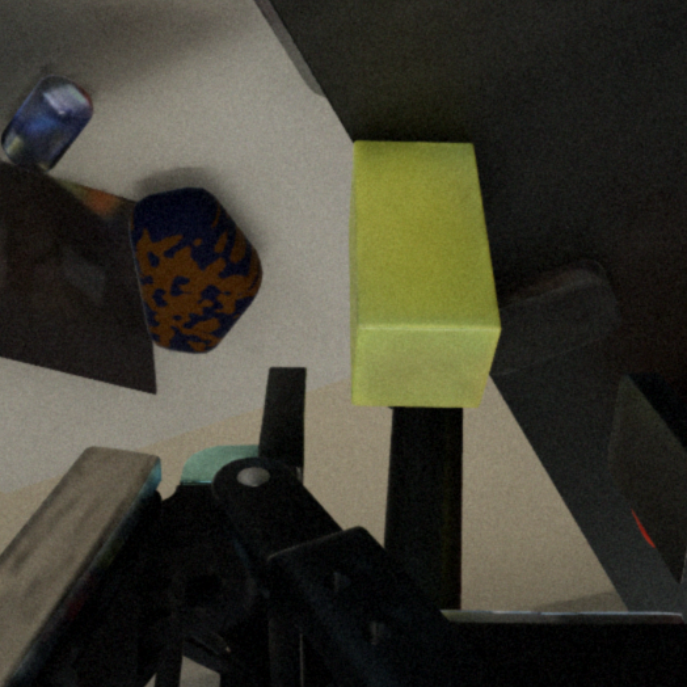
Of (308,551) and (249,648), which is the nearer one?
(308,551)

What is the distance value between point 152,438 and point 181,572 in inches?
60.87

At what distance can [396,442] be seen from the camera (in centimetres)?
25.4

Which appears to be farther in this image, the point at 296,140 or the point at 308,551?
the point at 296,140

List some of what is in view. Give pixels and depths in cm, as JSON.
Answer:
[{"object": "yellow block", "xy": [434, 311], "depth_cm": 18.2}]

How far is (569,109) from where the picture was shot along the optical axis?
0.693 feet

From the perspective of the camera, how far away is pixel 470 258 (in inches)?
7.56

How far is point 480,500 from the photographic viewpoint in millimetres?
1811

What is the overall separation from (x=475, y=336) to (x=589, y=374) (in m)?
0.12

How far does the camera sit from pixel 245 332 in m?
1.39

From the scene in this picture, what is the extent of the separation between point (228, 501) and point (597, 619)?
48mm

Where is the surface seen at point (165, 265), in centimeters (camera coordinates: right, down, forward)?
(-22.3, -9.8, 110.4)

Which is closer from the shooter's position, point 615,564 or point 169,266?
point 615,564

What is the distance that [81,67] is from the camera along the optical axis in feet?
3.33

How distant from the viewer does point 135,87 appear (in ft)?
3.40

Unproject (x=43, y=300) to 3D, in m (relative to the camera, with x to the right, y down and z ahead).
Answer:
(-0.447, -0.064, 1.308)

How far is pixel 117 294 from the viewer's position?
1300mm

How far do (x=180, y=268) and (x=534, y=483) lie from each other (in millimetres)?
952
